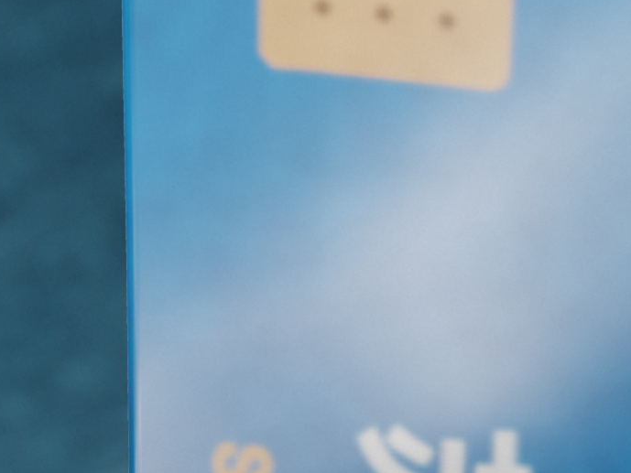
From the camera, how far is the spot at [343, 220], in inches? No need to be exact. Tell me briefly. It's roughly 4 inches from the lens.
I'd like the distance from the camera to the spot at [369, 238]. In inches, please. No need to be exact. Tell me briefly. Close to 4 inches.
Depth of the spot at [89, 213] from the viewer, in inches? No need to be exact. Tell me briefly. It's roughly 10 inches from the lens.
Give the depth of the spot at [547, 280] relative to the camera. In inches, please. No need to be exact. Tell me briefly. Close to 4 inches.
